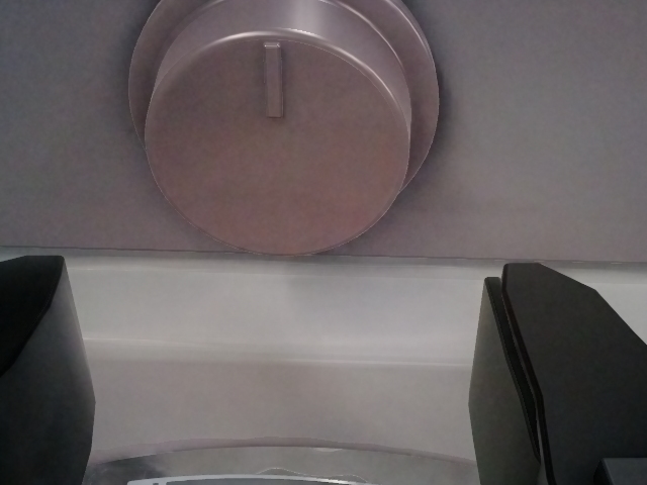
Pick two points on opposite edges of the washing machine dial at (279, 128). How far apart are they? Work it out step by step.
True size ≈ 4.8 cm
Edges: (135, 128), (435, 128)
Size in the image = 435 − 135 = 300 px
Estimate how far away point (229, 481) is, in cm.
16.7
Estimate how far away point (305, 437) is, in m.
0.156
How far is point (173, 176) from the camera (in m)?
0.111
